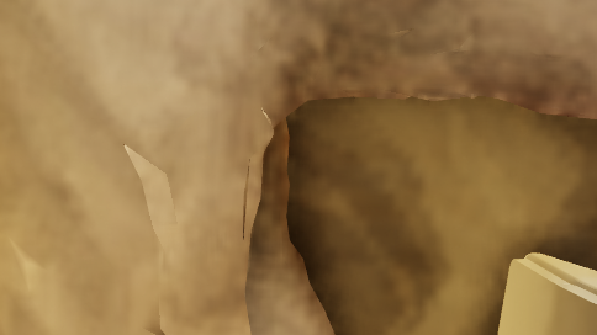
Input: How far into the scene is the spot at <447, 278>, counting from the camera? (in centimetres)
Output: 13.7 centimetres from the camera.
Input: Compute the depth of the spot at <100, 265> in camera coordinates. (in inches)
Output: Around 3.7 inches.
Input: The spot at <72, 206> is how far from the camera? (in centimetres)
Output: The spot at <72, 206> sits about 9.4 centimetres away.
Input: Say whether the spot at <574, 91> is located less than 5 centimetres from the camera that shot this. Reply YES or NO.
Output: NO
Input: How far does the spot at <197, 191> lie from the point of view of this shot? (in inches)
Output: The camera is 3.7 inches from the spot at <197, 191>.
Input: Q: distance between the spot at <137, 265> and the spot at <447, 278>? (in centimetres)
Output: Just about 4.9 centimetres.
